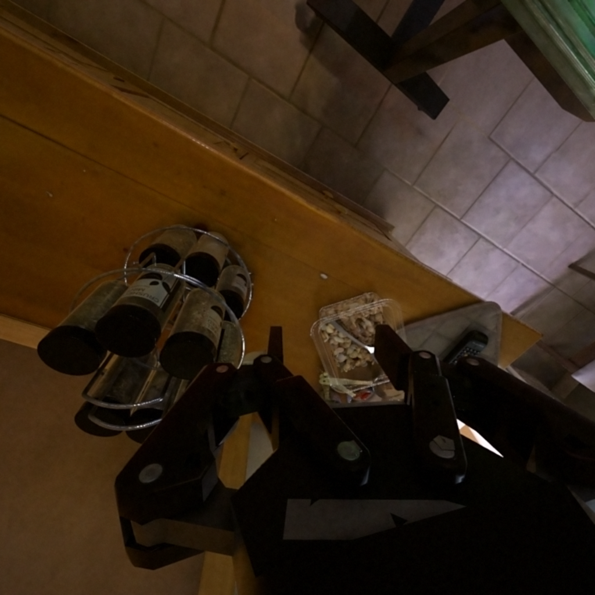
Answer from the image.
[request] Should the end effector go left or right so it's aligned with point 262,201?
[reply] left
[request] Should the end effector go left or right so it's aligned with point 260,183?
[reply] left
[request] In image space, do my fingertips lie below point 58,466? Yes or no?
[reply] no
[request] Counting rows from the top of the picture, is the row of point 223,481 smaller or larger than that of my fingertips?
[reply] larger
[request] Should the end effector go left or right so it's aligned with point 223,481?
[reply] left
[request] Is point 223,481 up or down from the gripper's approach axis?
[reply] down
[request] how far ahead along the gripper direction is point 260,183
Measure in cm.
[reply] 26.4
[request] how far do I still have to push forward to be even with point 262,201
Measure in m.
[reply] 0.269
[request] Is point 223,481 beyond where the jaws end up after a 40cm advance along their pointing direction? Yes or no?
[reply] no
